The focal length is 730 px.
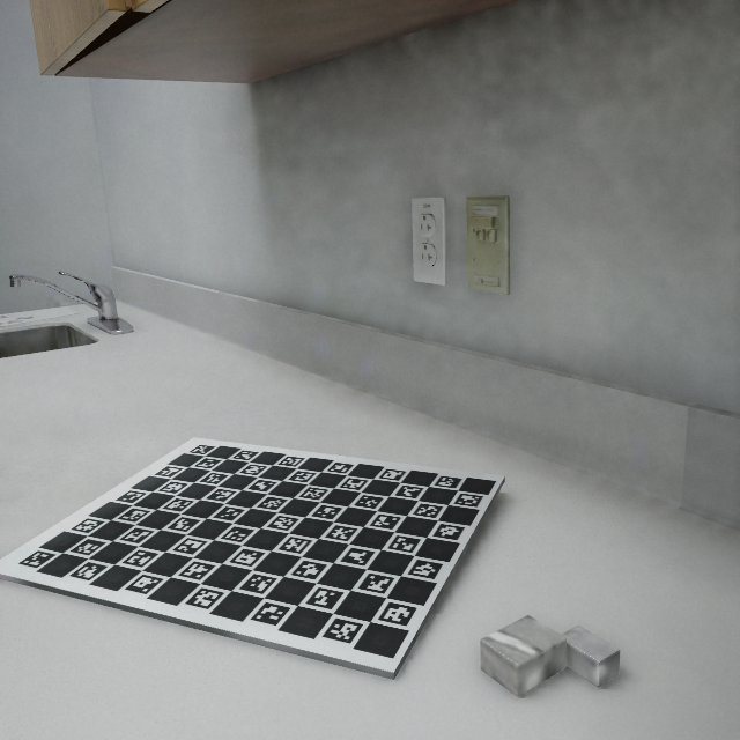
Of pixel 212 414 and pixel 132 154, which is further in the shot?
pixel 132 154

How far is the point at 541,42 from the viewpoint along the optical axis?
0.755 meters

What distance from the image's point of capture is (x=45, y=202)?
2197 millimetres

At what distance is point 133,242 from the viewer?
6.619 feet

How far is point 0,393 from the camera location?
1.220m

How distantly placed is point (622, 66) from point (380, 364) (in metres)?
0.536

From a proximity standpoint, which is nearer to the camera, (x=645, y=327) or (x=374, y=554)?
(x=374, y=554)

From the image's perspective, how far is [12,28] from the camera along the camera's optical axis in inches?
81.82

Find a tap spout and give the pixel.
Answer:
(16, 279)

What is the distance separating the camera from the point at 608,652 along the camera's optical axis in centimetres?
46.2

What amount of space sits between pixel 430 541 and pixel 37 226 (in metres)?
2.012

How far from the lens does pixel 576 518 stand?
0.687 meters

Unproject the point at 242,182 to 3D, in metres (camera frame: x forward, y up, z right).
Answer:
(1.391, 0.360, -0.245)

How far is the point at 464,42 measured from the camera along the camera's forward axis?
2.776ft

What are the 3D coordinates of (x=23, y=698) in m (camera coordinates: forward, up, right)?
(0.475, -0.215, -0.227)

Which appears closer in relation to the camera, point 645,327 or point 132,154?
point 645,327

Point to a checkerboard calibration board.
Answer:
(243,576)

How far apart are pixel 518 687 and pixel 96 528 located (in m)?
0.423

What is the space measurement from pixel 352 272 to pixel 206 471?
456 millimetres
